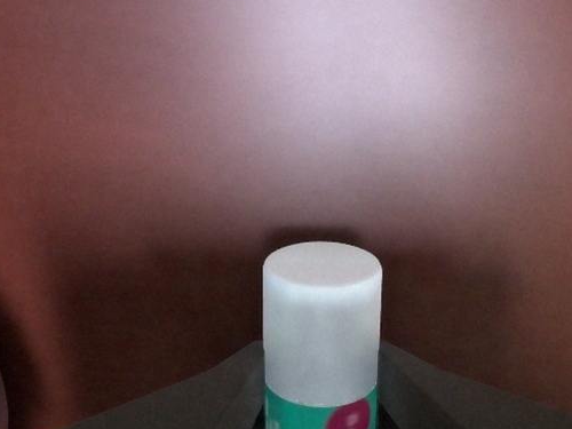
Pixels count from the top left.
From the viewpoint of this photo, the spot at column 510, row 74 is 13.8 centimetres away.
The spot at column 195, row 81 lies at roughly 13.9 centimetres from the camera.
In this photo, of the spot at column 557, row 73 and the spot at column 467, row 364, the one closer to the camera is the spot at column 557, row 73.
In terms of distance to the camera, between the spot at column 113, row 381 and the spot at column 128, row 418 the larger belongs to the spot at column 113, row 381.
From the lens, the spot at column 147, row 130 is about 14.3 centimetres away.
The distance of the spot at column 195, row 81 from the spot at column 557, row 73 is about 7.8 centimetres.
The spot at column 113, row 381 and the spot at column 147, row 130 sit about 6.4 centimetres from each other.
